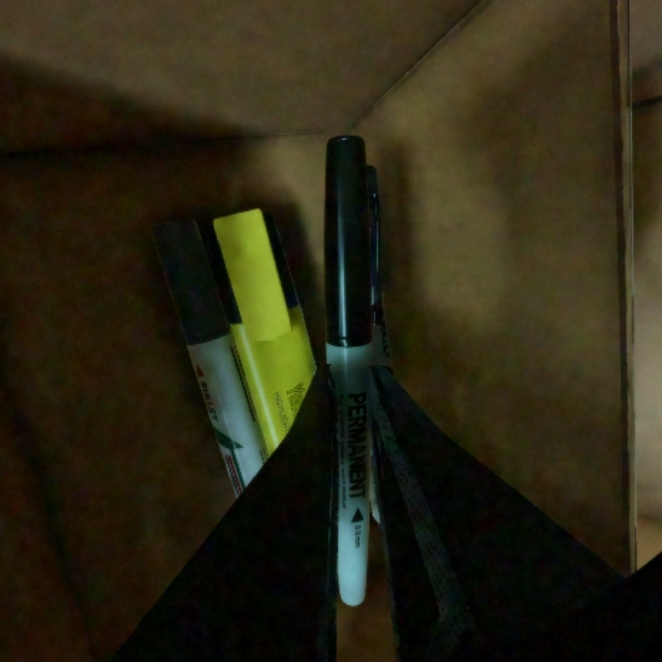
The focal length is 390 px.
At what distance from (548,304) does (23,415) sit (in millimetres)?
153

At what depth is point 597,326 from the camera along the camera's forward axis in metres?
0.069

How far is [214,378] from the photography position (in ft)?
0.411

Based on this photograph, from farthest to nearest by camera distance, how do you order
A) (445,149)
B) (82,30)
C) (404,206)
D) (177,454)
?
1. (177,454)
2. (404,206)
3. (445,149)
4. (82,30)

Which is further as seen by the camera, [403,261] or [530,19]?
[403,261]

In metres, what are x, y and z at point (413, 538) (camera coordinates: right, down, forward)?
(0.018, 0.045, 0.085)

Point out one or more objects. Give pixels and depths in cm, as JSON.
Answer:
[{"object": "white marker", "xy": [213, 370], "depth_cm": 12.5}]

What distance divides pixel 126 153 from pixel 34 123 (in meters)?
0.028

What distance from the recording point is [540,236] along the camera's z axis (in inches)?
3.02

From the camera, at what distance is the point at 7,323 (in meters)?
0.119

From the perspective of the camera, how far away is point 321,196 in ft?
0.472

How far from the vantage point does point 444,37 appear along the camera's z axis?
9.0 cm

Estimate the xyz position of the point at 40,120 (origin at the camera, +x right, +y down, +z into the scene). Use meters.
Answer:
(-0.073, -0.053, 0.097)

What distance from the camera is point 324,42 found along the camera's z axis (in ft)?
0.272

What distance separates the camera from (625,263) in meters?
0.062

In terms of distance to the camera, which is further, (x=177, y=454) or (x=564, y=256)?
(x=177, y=454)

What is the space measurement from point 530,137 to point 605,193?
1.9 centimetres

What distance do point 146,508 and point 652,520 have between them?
0.222 metres
